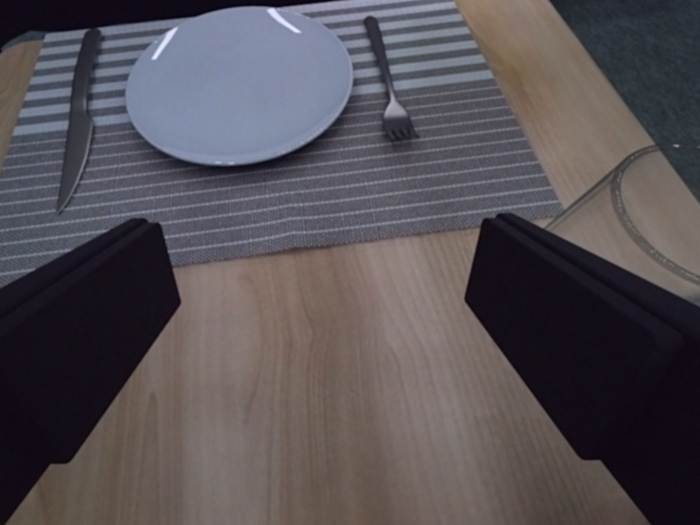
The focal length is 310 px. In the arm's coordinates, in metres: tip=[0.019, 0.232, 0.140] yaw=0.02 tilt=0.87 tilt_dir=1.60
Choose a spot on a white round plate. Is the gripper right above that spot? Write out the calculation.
White round plate: pixel (287, 69)
Where the gripper would land: (327, 346)
Offset right in the picture ≈ -0.032 m
Offset up in the picture ≈ 0.257 m
Picture right, in the arm's axes = (cos(yaw), sin(yaw)) = (cos(0.02), sin(0.02)) = (1.000, 0.020)
Picture up, in the arm's axes = (-sin(yaw), cos(yaw)) = (-0.020, 1.000)
Move = offset right × picture right + offset up × picture up = -0.032 × (1.000, 0.020) + 0.257 × (-0.020, 1.000) = (-0.037, 0.256) m
Goal = tip + move = (0.019, 0.232) + (-0.037, 0.256) = (-0.018, 0.488) m
Distance to move = √((-0.037)² + 0.256²) = 0.259 m
Lined up (within 0.02 m)? 0.259 ≥ 0.02, so no
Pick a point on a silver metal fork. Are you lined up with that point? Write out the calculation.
Silver metal fork: pixel (395, 120)
Where the gripper would land: (327, 346)
Offset right in the picture ≈ 0.065 m
Offset up in the picture ≈ 0.192 m
Picture right, in the arm's axes = (cos(yaw), sin(yaw)) = (cos(0.02), sin(0.02)) = (1.000, 0.020)
Picture up, in the arm's axes = (-sin(yaw), cos(yaw)) = (-0.020, 1.000)
Move = offset right × picture right + offset up × picture up = 0.065 × (1.000, 0.020) + 0.192 × (-0.020, 1.000) = (0.061, 0.193) m
Goal = tip + move = (0.019, 0.232) + (0.061, 0.193) = (0.080, 0.425) m
Distance to move = √(0.061² + 0.193²) = 0.202 m
Lined up (within 0.02 m)? 0.202 ≥ 0.02, so no
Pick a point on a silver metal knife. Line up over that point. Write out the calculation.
Silver metal knife: pixel (76, 160)
Where the gripper would land: (327, 346)
Offset right in the picture ≈ -0.213 m
Offset up in the picture ≈ 0.159 m
Picture right, in the arm's axes = (cos(yaw), sin(yaw)) = (cos(0.02), sin(0.02)) = (1.000, 0.020)
Picture up, in the arm's axes = (-sin(yaw), cos(yaw)) = (-0.020, 1.000)
Move = offset right × picture right + offset up × picture up = -0.213 × (1.000, 0.020) + 0.159 × (-0.020, 1.000) = (-0.216, 0.155) m
Goal = tip + move = (0.019, 0.232) + (-0.216, 0.155) = (-0.197, 0.387) m
Distance to move = √((-0.216)² + 0.155²) = 0.266 m
Lined up before moving (within 0.02 m)? 0.266 ≥ 0.02, so no
